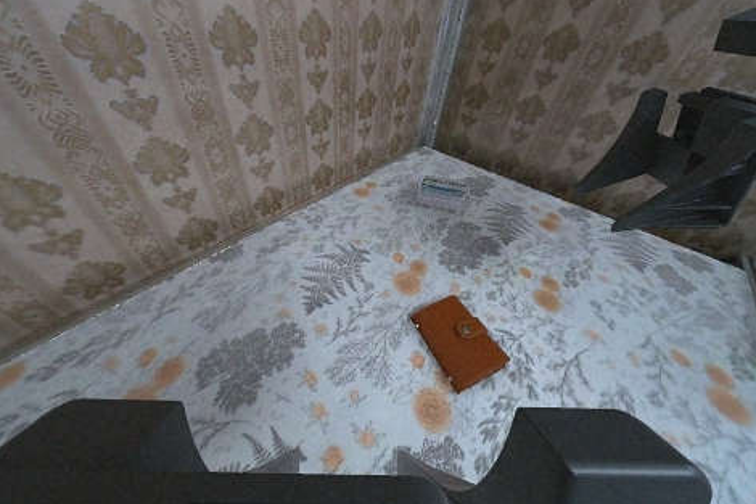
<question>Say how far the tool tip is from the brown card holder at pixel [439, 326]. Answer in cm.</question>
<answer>25.1 centimetres</answer>
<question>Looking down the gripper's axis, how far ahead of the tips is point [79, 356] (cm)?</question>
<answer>18.5 centimetres</answer>
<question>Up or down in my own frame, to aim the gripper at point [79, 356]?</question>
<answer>Down</answer>
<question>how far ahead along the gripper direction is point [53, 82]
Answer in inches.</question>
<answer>7.1 inches</answer>
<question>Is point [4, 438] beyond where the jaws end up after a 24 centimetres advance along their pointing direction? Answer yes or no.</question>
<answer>No</answer>
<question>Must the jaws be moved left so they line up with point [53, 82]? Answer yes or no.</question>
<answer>Yes</answer>
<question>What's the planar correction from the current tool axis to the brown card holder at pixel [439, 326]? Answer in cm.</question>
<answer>11.5 centimetres to the right / 5.6 centimetres down</answer>
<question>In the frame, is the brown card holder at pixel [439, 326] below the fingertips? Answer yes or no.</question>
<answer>No</answer>
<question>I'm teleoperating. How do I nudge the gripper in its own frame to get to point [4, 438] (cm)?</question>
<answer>34.3 centimetres to the left / 11.7 centimetres down / 11.8 centimetres forward</answer>
